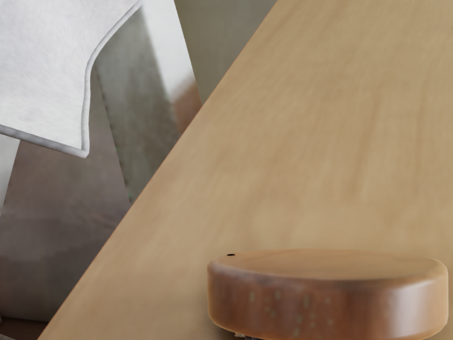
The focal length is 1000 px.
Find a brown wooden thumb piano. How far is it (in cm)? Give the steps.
Pixel: (328, 283)
Edges: (207, 310), (448, 310)
Apparent size = 448 - 207 = 241 px
Actual size ≈ 6.6 cm
Distance from the camera = focal length · actual size / apparent size = 1000 · 6.6 / 241 = 27.4 cm
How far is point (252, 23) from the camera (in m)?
1.426
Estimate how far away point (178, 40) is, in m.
0.492
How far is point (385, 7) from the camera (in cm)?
58.1
